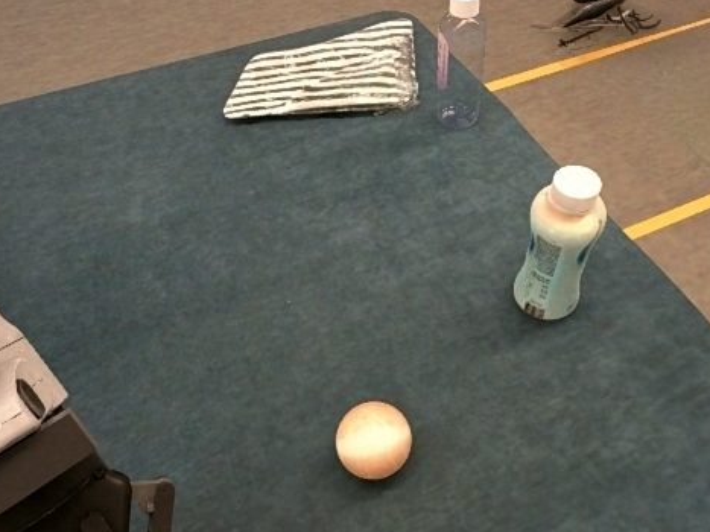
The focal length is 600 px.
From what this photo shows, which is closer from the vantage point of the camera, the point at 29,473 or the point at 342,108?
the point at 29,473

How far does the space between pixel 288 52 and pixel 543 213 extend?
560 millimetres

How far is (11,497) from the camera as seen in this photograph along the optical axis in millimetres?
327

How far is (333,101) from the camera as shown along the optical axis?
843mm

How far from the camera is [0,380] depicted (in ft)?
1.15

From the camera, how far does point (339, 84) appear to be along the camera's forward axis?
2.837 feet

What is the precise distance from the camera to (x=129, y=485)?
0.41 m

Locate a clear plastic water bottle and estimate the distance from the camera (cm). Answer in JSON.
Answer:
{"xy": [461, 93], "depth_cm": 76.3}

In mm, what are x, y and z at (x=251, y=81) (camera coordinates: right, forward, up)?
(-141, 883, 261)

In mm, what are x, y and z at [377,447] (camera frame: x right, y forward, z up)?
(20, 475, -146)

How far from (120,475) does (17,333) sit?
0.11m

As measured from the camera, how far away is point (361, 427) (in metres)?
0.48

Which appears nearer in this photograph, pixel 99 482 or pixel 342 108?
pixel 99 482

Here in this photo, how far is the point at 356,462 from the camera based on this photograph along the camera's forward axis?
480 mm

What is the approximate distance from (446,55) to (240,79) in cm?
31.5

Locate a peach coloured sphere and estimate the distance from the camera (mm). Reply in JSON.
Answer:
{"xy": [362, 452], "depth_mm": 476}

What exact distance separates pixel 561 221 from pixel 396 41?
1.774ft

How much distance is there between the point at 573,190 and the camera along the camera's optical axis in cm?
48.8
